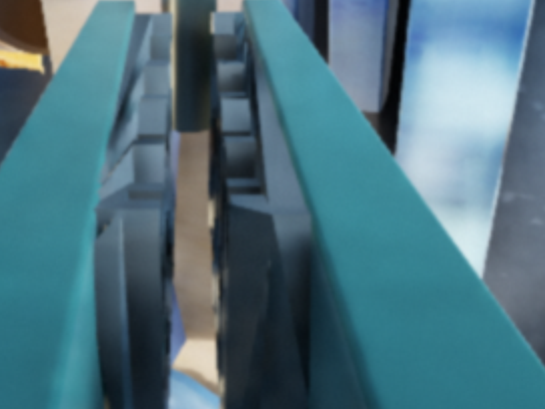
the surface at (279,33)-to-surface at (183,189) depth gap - 6.4 inches
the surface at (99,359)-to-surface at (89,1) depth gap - 6.4 inches
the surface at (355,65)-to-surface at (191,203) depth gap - 2.3 inches
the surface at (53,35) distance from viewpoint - 8.3 inches
